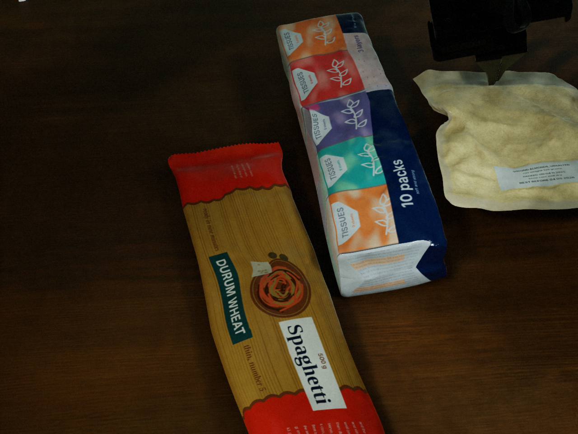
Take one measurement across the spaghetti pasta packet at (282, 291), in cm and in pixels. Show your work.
Physical size: about 8.1 cm
Endpoints: (209, 319), (323, 277)
Size in pixels = sqrt((323 - 209)^2 + (319 - 277)^2) = 121 px
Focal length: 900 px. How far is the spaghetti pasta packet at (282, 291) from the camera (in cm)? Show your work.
Depth = focal length * physical size / size in pixels = 900 * 8.1 / 121 = 60.2 cm
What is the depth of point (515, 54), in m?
0.69
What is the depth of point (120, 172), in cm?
72.4
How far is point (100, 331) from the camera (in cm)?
60.7
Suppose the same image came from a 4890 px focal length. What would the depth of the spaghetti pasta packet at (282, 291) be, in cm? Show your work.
Depth = focal length * physical size / size in pixels = 4890 * 8.1 / 121 = 327.3 cm
